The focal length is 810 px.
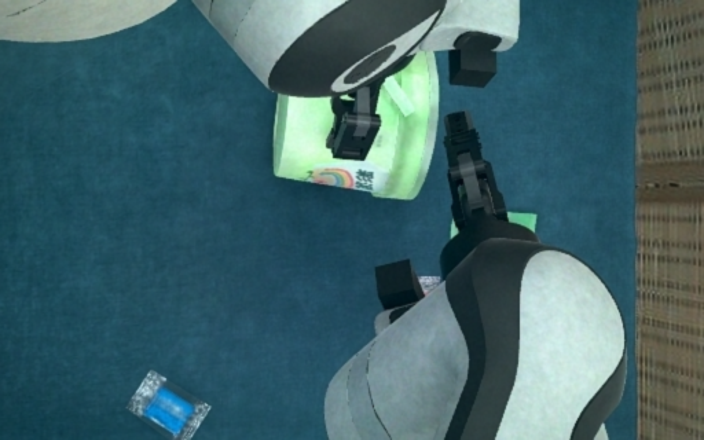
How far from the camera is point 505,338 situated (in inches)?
13.92

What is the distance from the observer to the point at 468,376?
0.35m

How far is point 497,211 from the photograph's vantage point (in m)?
0.59

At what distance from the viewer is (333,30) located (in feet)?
1.21

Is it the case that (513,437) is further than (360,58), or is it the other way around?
(360,58)

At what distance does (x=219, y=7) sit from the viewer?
387 millimetres

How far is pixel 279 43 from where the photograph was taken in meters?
0.37

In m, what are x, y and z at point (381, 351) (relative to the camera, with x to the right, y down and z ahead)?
(0.016, 0.070, 0.428)

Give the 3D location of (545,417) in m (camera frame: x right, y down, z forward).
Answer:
(0.081, 0.083, 0.339)

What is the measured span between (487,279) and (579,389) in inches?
2.48

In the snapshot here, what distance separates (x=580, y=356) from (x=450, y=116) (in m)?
0.32

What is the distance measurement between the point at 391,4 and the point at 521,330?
16.2 centimetres

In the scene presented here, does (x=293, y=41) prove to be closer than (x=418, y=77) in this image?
Yes

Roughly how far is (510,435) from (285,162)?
40.5 cm

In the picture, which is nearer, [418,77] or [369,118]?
[369,118]

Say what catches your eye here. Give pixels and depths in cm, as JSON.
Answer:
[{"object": "blue wrapped block", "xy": [178, 410], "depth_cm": 74.2}]

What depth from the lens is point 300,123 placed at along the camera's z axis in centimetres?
66.6

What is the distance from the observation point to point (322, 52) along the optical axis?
1.232 feet
